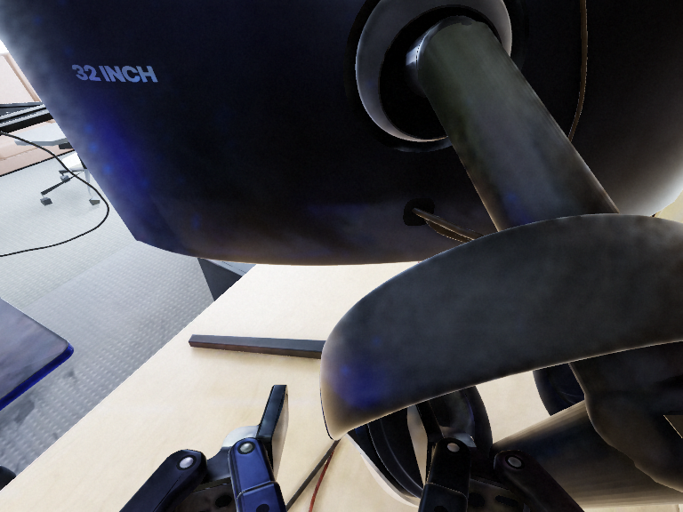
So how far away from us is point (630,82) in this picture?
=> 0.249 meters
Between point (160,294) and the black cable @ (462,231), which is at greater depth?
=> Point (160,294)
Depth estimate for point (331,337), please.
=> 0.154 meters
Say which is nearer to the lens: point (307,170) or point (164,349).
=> Point (307,170)
